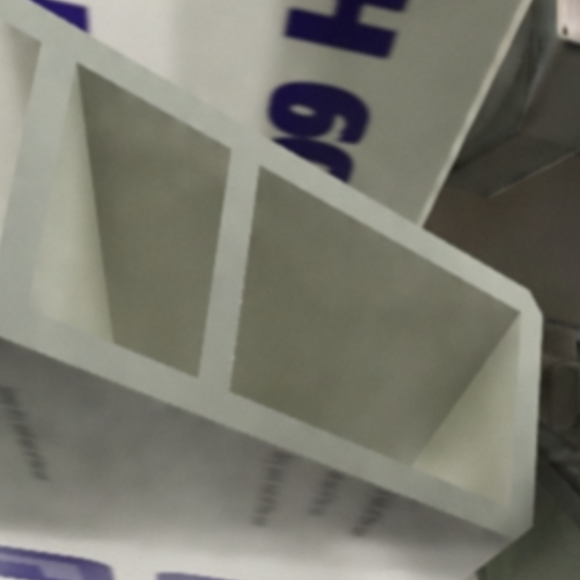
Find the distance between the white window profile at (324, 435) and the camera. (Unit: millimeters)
The depth is 98 mm.
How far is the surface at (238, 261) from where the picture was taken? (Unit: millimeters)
It's 94 mm away.
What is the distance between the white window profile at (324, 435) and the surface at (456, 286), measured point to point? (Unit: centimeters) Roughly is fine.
My estimate is 2 cm.
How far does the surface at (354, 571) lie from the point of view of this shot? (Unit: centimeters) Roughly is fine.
About 14 cm from the camera.
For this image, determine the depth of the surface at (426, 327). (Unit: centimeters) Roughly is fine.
I'd estimate 13 cm.
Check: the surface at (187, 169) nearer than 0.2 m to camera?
yes
